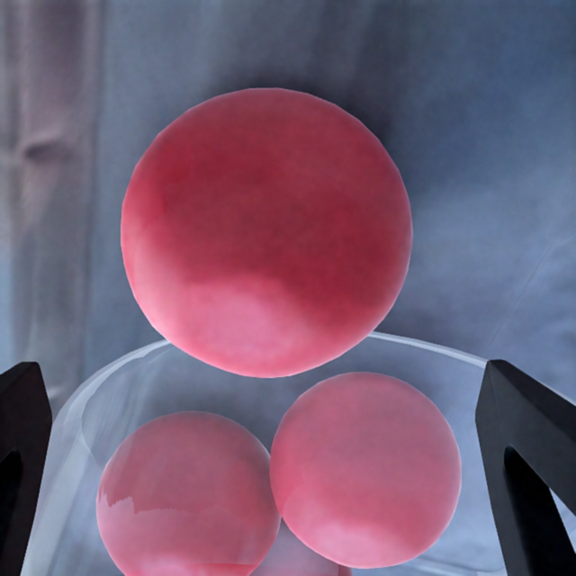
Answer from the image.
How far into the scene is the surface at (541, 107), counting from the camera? I'd estimate 15.4 cm.
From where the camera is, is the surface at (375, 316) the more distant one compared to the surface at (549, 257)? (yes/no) no
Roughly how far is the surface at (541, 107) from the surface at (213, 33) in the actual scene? My estimate is 7.6 cm.
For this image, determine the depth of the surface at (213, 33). Looks like 15.0 cm.
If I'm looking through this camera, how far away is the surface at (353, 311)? Somewhere near 12.8 cm.
